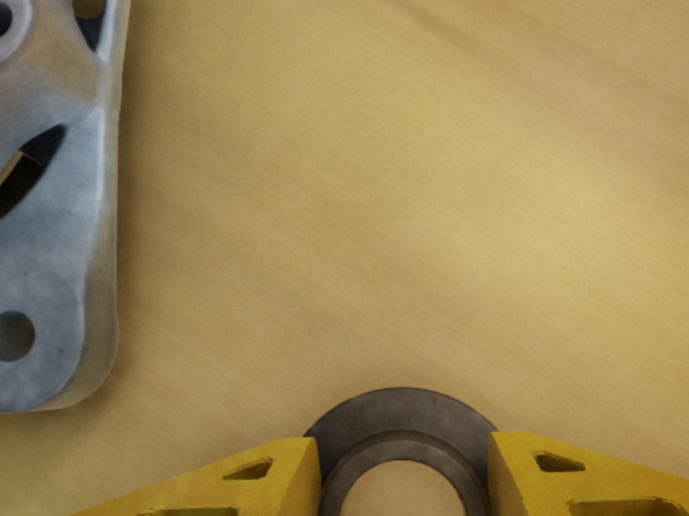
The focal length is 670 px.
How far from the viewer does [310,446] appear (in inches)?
3.52

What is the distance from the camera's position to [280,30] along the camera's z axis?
145 millimetres

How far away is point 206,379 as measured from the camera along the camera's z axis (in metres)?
0.13

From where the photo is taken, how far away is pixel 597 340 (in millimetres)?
128

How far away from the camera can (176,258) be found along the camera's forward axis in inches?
5.43

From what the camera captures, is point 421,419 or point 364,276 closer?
point 421,419

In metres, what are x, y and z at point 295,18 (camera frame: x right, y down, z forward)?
(-0.010, -0.052, 0.145)

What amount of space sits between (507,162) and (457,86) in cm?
1.9

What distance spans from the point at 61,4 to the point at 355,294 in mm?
75

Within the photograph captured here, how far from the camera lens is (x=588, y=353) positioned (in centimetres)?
12.7

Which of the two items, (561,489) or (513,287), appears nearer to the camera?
(561,489)

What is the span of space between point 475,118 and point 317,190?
0.118 ft

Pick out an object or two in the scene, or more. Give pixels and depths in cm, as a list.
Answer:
- dark flanged ring (406,419): 9.8 cm

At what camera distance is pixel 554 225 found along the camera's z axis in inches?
5.20

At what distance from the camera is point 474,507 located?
89 millimetres

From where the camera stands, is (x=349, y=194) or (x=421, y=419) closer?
(x=421, y=419)

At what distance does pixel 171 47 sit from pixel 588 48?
8.9 cm

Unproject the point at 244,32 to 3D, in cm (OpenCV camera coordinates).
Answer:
(-2.2, -4.9, 14.5)
